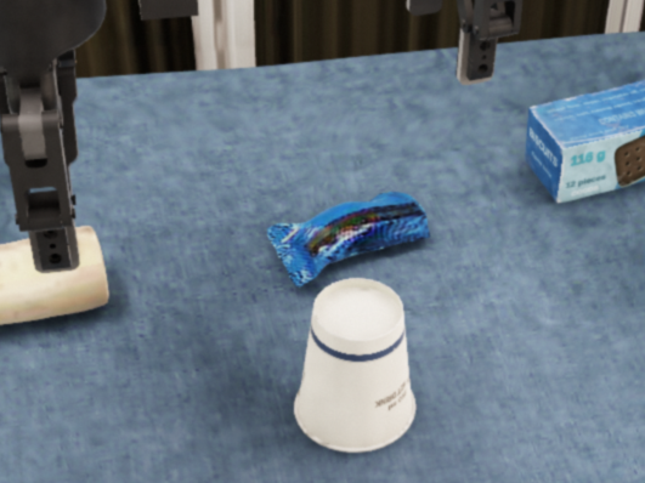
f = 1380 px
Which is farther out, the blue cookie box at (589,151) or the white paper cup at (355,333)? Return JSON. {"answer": "blue cookie box"}
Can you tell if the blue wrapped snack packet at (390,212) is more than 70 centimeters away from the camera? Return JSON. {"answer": true}
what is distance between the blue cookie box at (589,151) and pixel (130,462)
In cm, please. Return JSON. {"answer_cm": 40.1}
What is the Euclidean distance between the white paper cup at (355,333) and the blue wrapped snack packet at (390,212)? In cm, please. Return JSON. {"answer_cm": 19.4}
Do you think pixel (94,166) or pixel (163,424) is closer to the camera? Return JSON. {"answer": "pixel (163,424)"}
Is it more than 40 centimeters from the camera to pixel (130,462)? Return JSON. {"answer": true}
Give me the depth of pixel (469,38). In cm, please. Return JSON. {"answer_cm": 81.0}
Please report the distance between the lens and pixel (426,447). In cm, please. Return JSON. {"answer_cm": 83.9}
